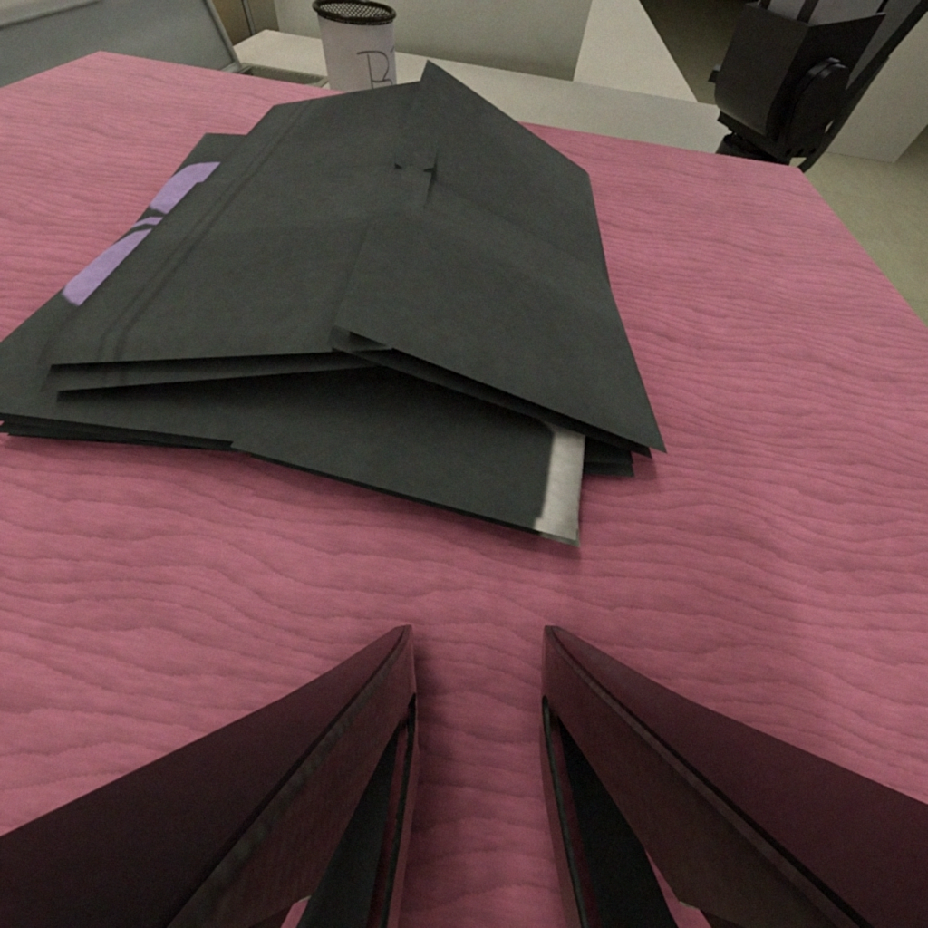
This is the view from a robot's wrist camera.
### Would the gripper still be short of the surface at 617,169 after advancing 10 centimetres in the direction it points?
Yes

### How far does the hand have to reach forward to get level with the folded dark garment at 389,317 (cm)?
Approx. 1.1 centimetres.

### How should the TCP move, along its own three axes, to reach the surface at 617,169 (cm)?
Move the gripper 8.7 centimetres to the right, 17.9 centimetres up and 18.3 centimetres forward.

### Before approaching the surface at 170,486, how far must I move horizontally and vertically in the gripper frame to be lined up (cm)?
The in-plane displacement from the gripper axis to the surface at 170,486 amounts to 7.4 centimetres to the left and 2.8 centimetres up.

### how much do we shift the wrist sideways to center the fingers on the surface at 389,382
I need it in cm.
Around 2.0 centimetres to the left.

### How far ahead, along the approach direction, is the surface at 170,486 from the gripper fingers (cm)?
Around 2.5 centimetres forward.

